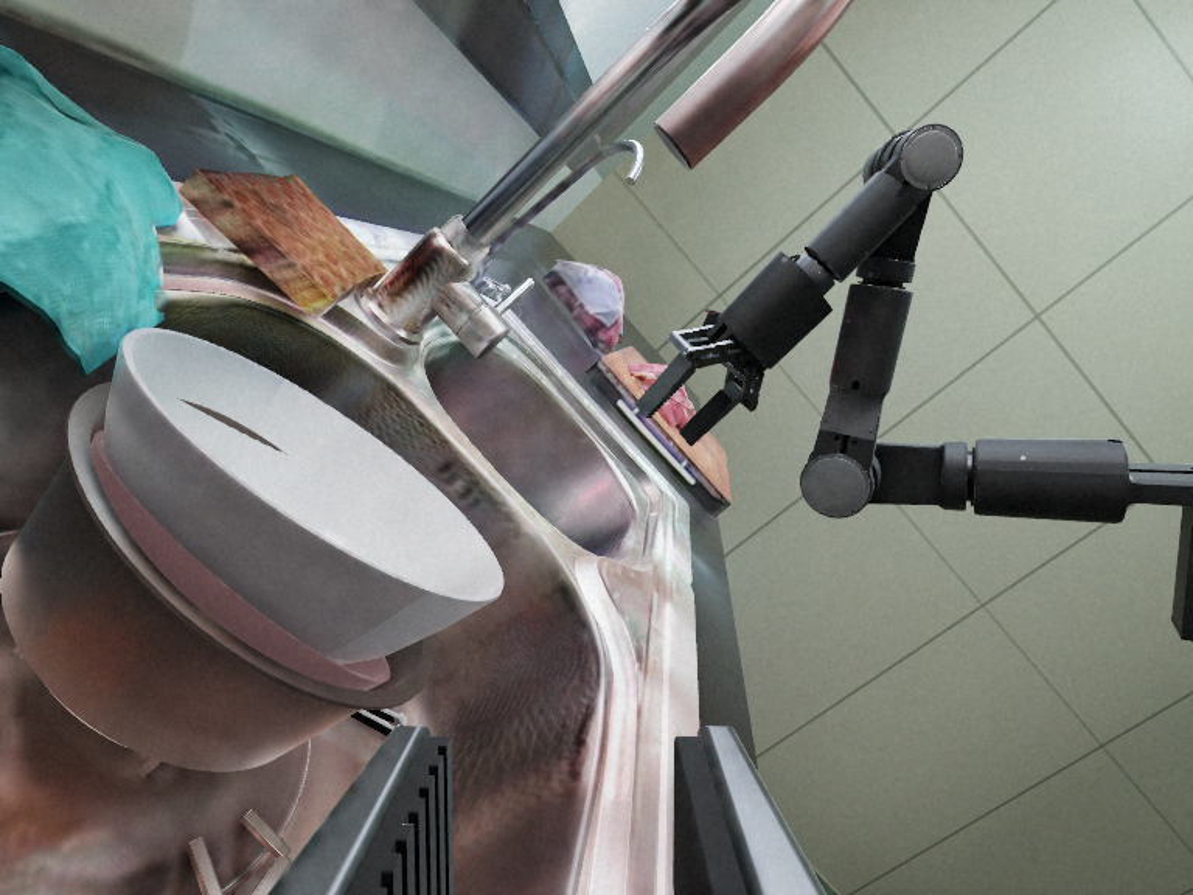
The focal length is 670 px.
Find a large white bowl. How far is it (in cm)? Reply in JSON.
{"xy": [403, 564], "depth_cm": 38.7}
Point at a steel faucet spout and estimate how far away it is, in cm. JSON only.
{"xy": [779, 42], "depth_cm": 24.5}
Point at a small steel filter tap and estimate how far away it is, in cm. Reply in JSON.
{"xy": [564, 182], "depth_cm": 55.2}
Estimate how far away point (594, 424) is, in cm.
76.7
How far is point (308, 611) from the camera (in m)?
0.247
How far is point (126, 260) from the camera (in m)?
0.283
